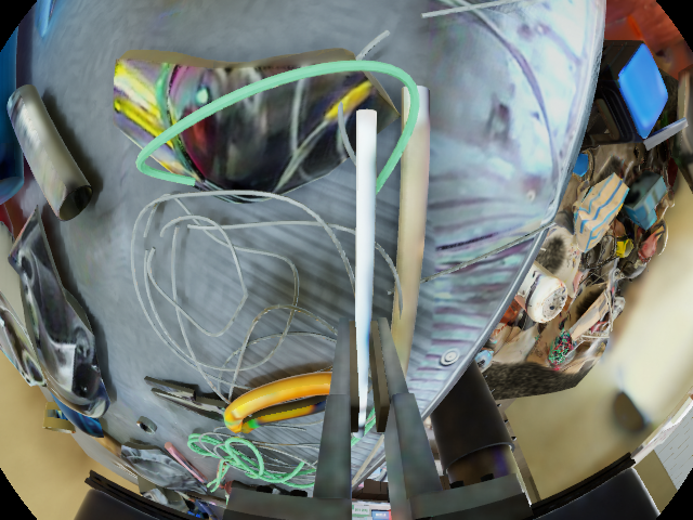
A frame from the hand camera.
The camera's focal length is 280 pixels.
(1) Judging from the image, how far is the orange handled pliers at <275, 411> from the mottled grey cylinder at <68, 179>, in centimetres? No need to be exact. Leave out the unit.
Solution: 24
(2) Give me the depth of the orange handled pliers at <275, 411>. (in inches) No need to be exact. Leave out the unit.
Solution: 8
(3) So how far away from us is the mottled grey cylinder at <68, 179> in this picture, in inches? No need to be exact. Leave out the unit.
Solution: 4
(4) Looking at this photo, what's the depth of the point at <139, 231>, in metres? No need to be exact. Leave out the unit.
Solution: 0.16
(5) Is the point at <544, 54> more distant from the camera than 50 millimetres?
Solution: Yes
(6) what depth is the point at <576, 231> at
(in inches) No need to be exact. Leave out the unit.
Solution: 43
